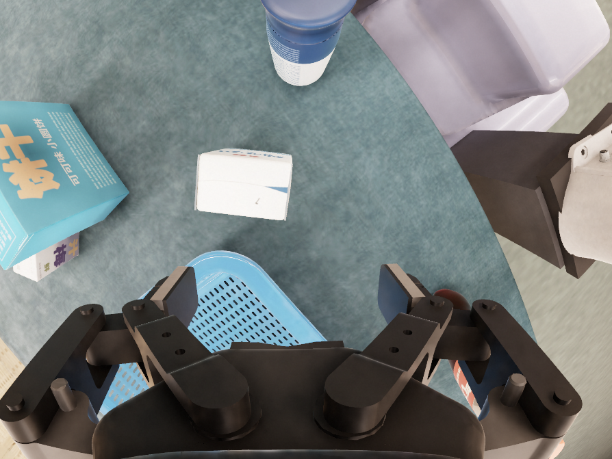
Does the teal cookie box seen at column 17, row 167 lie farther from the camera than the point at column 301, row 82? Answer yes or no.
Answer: No
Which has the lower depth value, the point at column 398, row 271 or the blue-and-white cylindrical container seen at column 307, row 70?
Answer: point at column 398, row 271
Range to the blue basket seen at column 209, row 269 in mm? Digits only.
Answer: 229
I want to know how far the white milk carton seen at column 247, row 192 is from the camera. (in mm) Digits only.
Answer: 216
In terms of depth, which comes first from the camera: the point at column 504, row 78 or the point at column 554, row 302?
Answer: point at column 504, row 78
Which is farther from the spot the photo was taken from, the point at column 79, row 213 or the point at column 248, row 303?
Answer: point at column 248, row 303
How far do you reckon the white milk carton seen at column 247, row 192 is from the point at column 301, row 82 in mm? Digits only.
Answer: 125
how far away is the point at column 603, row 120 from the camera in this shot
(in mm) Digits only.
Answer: 290
